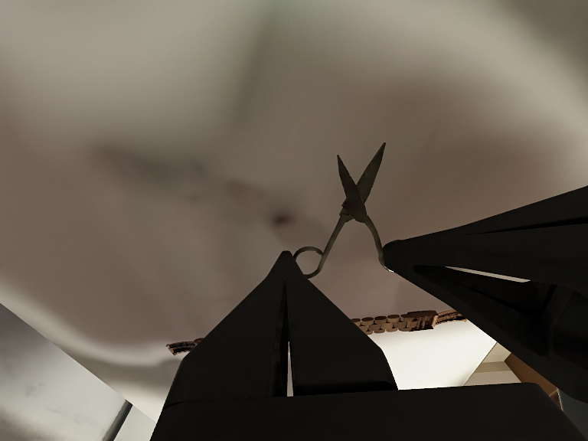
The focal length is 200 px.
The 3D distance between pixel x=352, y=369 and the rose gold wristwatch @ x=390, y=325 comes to 13 cm.
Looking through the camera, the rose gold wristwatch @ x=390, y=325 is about 15 cm away.
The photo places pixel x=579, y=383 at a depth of 7 cm.
